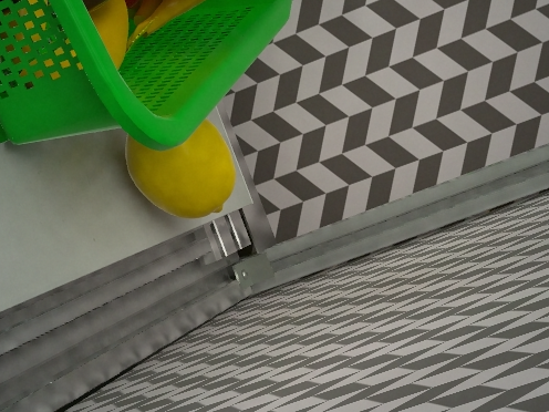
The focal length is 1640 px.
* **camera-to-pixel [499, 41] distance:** 1.23 m
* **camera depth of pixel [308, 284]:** 1.24 m
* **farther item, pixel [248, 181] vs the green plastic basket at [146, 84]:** pixel [248, 181]
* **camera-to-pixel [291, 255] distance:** 1.29 m
